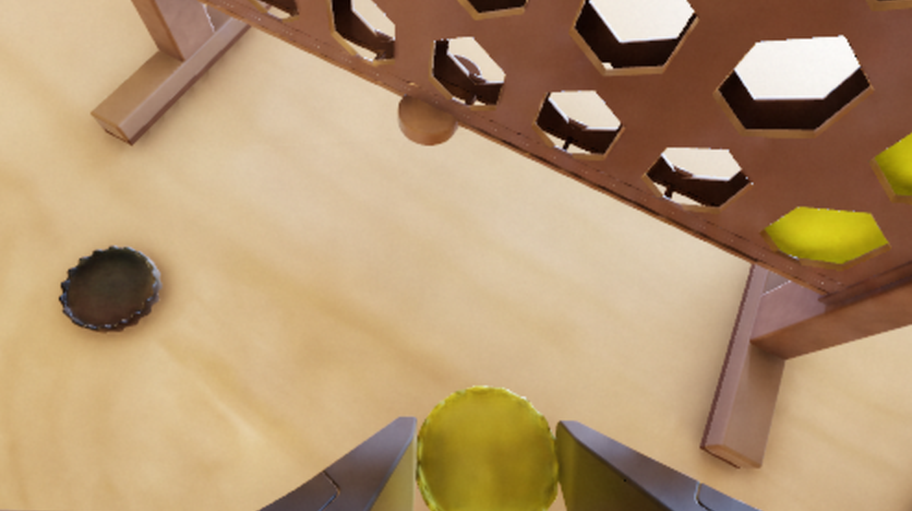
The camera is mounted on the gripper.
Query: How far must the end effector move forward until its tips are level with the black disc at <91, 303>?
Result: 6 cm.
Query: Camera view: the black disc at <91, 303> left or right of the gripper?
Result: Left.
